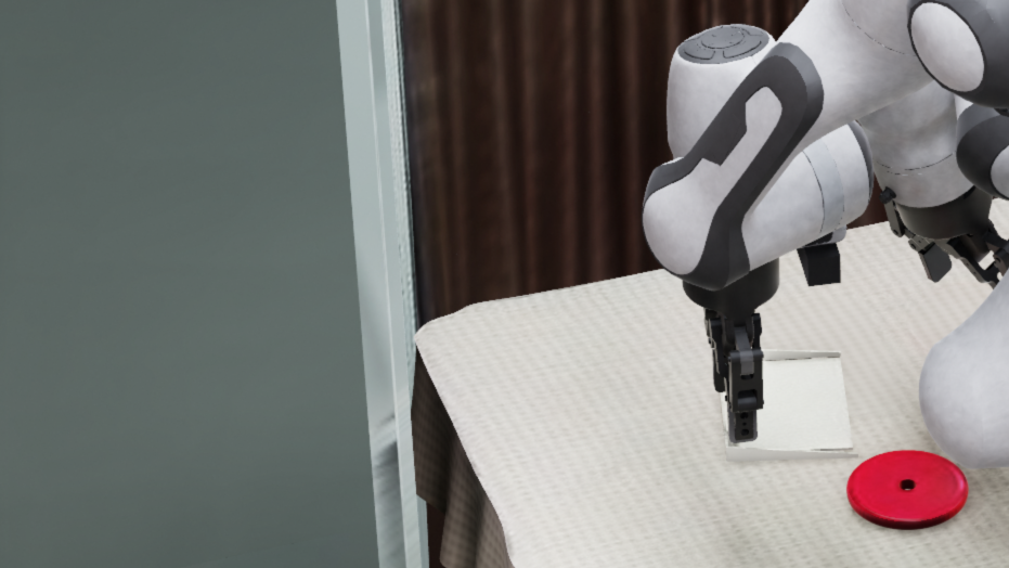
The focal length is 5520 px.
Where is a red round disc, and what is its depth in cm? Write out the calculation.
Pixel: (919, 490)
Edge pixels: (846, 489), (968, 489)
Size in pixels = 968 - 846 = 122 px
Actual size: about 9.7 cm
Depth = focal length * actual size / size in pixels = 5520 * 9.7 / 122 = 438.9 cm
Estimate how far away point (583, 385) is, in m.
4.534
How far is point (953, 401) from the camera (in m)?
3.876
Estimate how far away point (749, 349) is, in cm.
419.5
